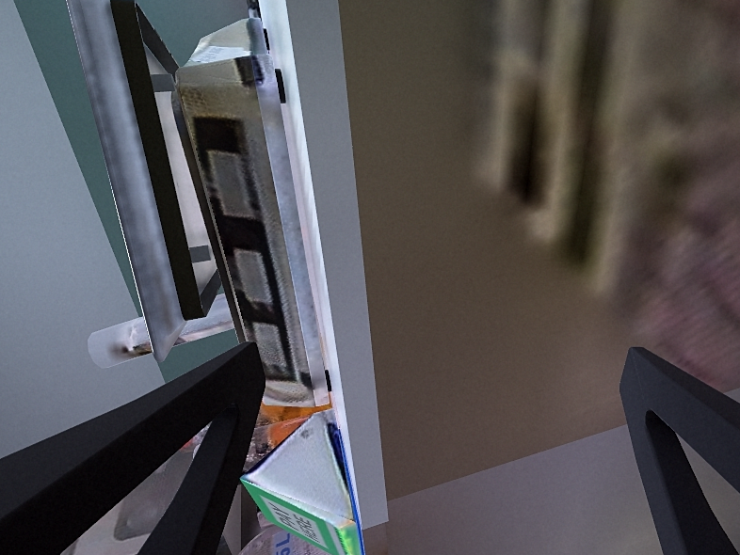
Q: How far left or right, up or down, and forward or back must the fingertips move to reach pixel (196, 70)?
A: 7.2 in to the left, then 1.2 in up, then 10.7 in forward.
Q: How far does the beige scale located at (260, 241) lie from the point of view of this shot?
A: Around 15.6 in.
Q: how far is pixel (243, 230) off the gripper centerline, left or right?
A: 6.7 in to the left.
Q: What 3D move, in the hand's own frame, puts the fingertips on pixel (315, 538)?
A: 4.9 in to the left, then 15.2 in down, then 6.7 in forward.
Q: The beige scale located at (260, 241) sideways from the fingers: how far?
A: 6.2 in to the left.
